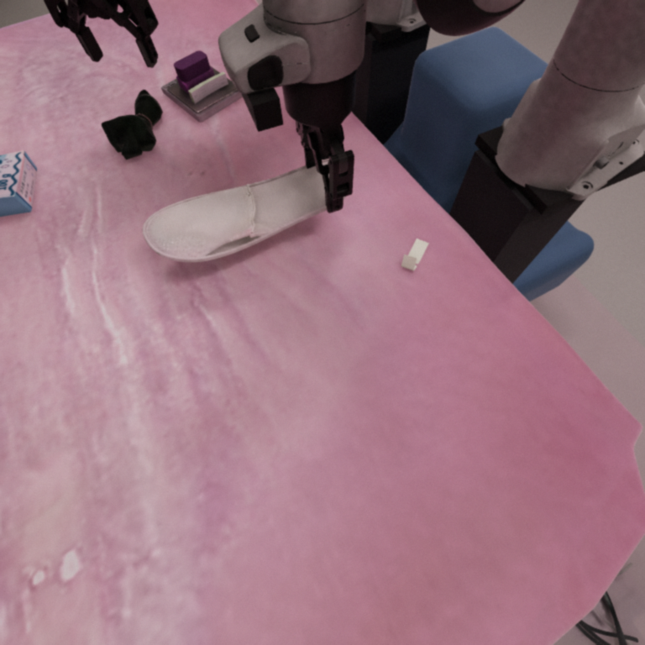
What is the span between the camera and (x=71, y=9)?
47.7cm

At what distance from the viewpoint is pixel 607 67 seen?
0.394 metres

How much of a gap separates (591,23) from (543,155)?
0.486 ft

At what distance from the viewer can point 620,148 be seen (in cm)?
52.3

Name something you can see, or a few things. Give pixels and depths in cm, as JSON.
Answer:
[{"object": "bent white strip", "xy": [410, 259], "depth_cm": 48.5}, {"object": "white slipper", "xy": [201, 228], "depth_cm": 44.2}, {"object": "black bundled cloth", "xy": [132, 138], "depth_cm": 58.5}, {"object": "curved light green block", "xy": [207, 87], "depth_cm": 63.8}, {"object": "kitchen scale", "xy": [172, 89], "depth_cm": 66.0}]

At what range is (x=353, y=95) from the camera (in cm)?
35.8

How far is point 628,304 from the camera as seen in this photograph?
126.3 cm

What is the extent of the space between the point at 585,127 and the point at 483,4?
33.1 centimetres

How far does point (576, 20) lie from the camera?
0.397 m

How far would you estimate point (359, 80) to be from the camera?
2.762 feet

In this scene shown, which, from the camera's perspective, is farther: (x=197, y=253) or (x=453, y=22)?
(x=197, y=253)

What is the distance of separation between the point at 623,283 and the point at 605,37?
123.0 centimetres

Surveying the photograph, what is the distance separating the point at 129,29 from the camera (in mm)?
488

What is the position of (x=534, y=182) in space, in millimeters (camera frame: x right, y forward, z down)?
(314, 528, -207)

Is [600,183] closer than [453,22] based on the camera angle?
No

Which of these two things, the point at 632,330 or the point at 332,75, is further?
the point at 632,330

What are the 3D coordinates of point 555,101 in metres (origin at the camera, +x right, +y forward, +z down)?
(0.294, 0.450, -0.279)

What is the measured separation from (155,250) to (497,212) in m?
0.533
